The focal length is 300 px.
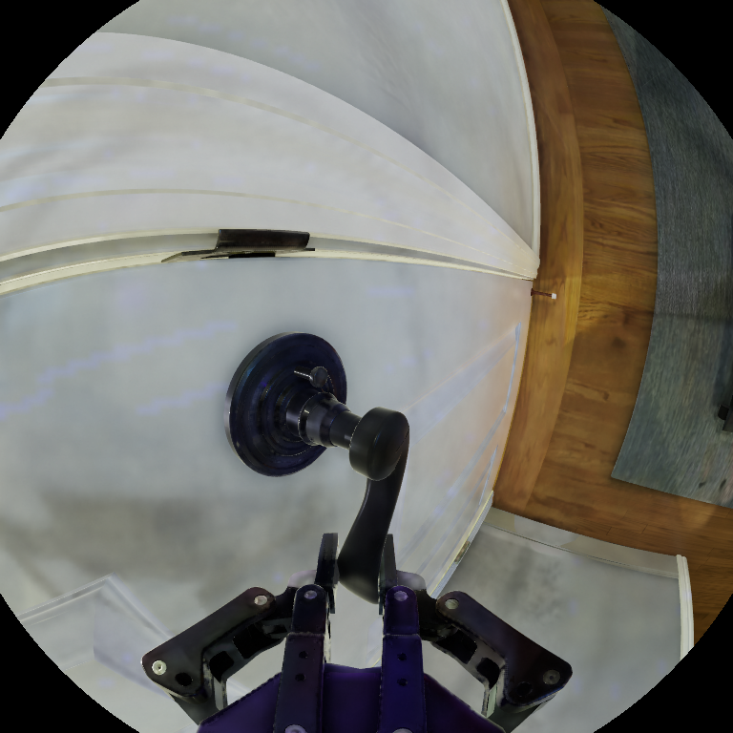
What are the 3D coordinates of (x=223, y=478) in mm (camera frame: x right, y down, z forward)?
(-57, 45, 104)

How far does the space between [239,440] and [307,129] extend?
12.0cm

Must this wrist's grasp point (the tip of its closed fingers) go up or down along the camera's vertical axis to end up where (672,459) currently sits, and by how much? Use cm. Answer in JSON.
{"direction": "down", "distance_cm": 21.7}

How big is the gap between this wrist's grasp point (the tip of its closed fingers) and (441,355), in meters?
0.175

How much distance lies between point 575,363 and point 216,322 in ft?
3.208

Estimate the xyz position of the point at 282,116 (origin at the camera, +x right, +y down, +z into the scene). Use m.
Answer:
(-0.029, -0.088, 0.075)

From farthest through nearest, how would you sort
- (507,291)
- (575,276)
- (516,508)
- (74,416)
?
1. (516,508)
2. (575,276)
3. (507,291)
4. (74,416)

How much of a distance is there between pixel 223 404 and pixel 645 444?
1.129 m

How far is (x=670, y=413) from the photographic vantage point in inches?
22.47

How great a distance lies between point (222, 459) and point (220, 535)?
3.9 cm

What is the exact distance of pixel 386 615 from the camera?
77mm

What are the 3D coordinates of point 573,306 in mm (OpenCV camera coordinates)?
(626, -181, 737)

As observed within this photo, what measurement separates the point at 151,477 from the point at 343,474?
0.374ft

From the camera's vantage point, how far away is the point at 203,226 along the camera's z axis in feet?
0.246

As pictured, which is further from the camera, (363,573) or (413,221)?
(413,221)

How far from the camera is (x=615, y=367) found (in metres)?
0.686

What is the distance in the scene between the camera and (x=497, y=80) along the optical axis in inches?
12.14

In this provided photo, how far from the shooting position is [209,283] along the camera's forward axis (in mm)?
86

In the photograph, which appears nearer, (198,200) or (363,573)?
(198,200)

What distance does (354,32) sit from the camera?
9.2 centimetres

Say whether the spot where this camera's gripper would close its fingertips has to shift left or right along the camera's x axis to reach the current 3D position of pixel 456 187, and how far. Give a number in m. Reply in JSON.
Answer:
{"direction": "right", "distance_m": 0.073}

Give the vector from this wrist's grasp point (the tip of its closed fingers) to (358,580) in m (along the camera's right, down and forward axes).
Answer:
(0.001, 0.001, -0.025)

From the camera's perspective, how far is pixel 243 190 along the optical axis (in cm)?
7.8

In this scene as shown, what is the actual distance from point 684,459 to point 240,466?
121.8 cm

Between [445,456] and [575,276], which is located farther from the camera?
[575,276]

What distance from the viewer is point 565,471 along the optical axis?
84.8cm

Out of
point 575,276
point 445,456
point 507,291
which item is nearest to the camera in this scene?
point 445,456
